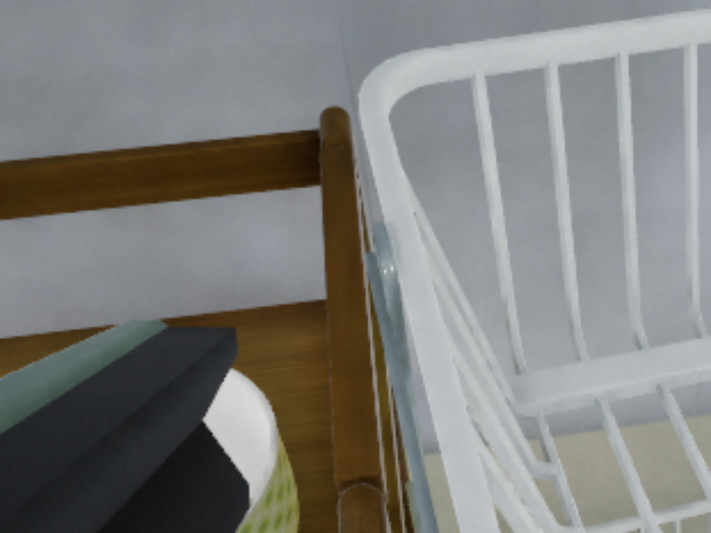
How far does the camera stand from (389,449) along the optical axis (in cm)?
33.4

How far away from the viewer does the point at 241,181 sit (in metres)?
0.36

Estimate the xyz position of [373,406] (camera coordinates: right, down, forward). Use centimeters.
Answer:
(0.6, 4.0, 24.3)

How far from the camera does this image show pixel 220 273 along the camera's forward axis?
0.54 meters

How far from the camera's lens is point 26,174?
1.182 feet

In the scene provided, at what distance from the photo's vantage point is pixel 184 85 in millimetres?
452

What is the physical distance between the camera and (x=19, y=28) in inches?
17.00

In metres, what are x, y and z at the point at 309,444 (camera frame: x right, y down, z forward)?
(-0.018, 0.077, 0.364)

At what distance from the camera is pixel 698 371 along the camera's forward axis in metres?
0.26

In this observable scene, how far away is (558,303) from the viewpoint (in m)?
0.57

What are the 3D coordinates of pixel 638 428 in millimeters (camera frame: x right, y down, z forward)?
(231, 132, 660)

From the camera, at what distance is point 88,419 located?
0.07 metres
